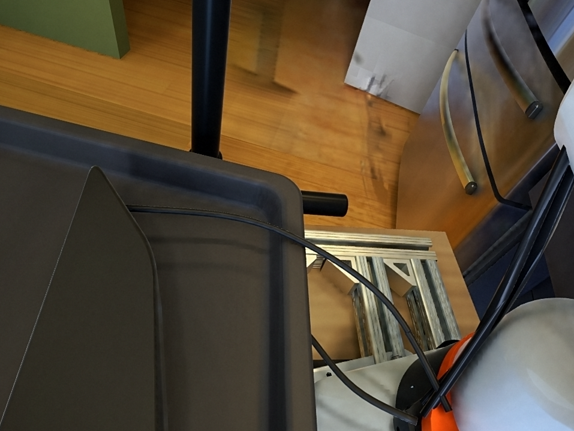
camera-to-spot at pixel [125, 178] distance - 31 centimeters
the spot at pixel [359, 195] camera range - 165 centimeters
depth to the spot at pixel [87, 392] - 16 centimeters
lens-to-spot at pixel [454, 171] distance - 106 centimeters
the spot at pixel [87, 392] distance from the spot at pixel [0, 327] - 11 centimeters
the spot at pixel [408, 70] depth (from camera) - 198 centimeters
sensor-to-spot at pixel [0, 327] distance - 23 centimeters
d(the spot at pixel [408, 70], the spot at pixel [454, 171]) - 113 centimeters
